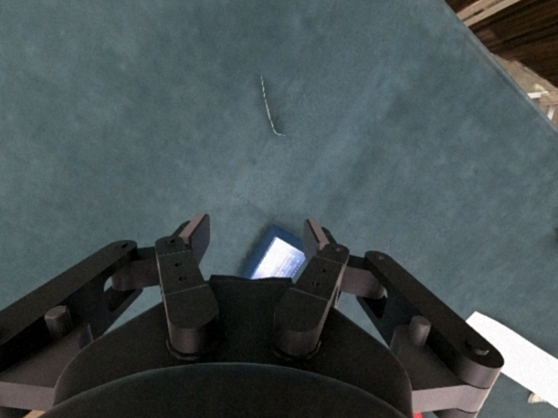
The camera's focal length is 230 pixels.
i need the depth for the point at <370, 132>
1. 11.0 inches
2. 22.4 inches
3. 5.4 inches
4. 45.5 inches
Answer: 1. 11.0 inches
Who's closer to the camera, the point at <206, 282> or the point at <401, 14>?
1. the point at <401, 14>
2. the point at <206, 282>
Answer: 2. the point at <206, 282>
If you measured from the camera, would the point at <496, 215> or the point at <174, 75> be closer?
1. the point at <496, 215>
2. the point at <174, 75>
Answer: 2. the point at <174, 75>
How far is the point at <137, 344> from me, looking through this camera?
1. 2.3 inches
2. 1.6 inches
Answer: 1. 2.3 inches
